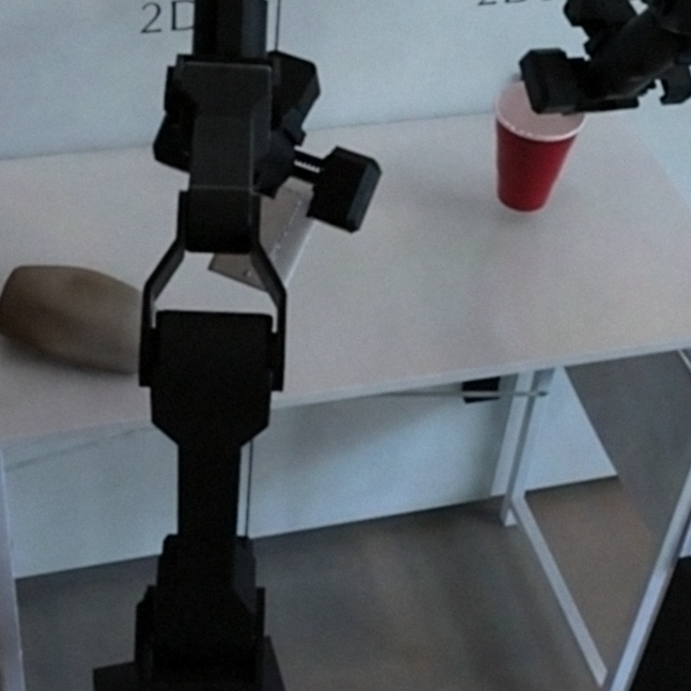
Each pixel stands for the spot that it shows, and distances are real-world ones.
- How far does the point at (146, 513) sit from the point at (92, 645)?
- 0.19 m
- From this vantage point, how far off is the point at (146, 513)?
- 2.07 m
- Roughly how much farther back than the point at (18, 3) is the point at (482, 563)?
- 0.74 m
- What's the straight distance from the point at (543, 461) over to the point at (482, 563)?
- 0.18 m
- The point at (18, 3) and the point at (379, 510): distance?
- 1.02 m
